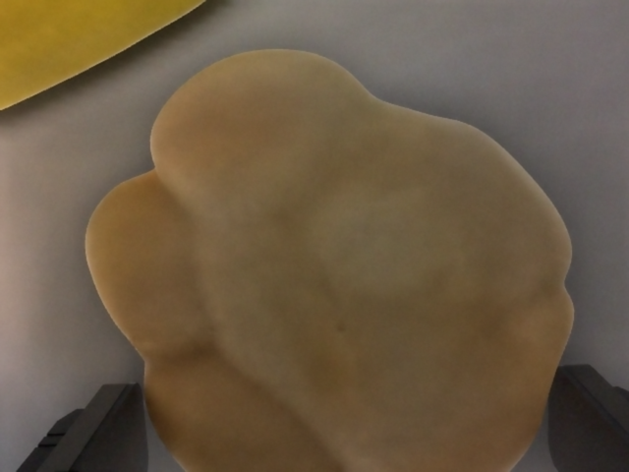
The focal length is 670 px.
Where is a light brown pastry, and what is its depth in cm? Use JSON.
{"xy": [437, 276], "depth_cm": 11.6}
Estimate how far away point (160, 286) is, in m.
0.121
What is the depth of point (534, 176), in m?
0.153
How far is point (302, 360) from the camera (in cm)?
12.2
